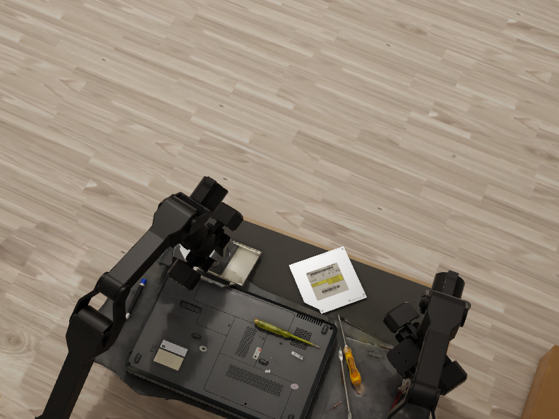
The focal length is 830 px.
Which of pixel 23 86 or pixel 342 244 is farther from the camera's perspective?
pixel 23 86

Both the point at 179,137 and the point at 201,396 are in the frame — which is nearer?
the point at 201,396

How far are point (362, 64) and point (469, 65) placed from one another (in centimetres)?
31.7

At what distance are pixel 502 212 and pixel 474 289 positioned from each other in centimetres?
24.3

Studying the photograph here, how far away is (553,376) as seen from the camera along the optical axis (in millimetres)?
1913

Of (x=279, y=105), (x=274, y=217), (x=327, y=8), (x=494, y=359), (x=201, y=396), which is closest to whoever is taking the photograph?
(x=201, y=396)

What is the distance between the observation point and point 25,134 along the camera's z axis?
7.527 feet

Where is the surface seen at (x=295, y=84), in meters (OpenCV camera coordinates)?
(0.047, -0.362, 2.404)

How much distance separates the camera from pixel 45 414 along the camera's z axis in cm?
151.3

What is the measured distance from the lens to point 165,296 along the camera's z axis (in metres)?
1.754

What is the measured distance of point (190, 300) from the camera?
175.1 centimetres

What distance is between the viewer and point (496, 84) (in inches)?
95.56

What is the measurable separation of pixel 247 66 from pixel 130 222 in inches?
23.34

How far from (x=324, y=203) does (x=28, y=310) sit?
2.650ft

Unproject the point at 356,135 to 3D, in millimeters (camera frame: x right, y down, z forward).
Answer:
(214, -206, 2329)

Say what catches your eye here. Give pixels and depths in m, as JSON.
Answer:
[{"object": "yellow screwdriver", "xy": [357, 380], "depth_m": 1.694}, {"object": "black laptop", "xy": [193, 355], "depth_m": 1.698}, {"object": "flat silver laptop component", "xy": [334, 285], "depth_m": 1.805}]

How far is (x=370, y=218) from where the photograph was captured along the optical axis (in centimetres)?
221.1

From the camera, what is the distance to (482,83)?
2.427m
